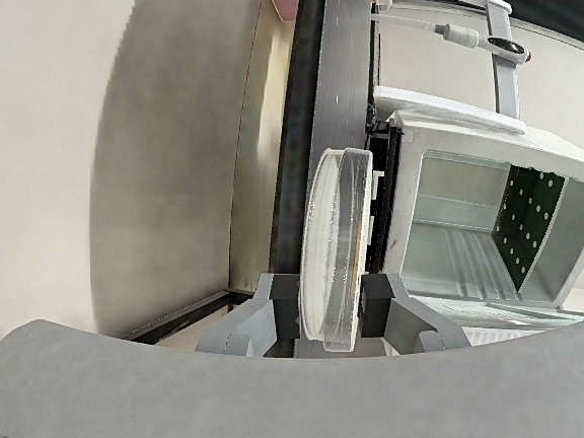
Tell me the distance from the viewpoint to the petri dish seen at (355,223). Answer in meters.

It's about 0.088 m away.

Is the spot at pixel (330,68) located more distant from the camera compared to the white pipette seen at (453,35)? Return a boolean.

false

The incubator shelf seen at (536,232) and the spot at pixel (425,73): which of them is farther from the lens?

It's the spot at pixel (425,73).

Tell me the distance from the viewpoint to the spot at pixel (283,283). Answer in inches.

That's 3.7 in.

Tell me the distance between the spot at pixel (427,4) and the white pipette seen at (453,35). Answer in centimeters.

About 91.5 cm.

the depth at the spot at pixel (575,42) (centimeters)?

I'd estimate 65.9 cm.

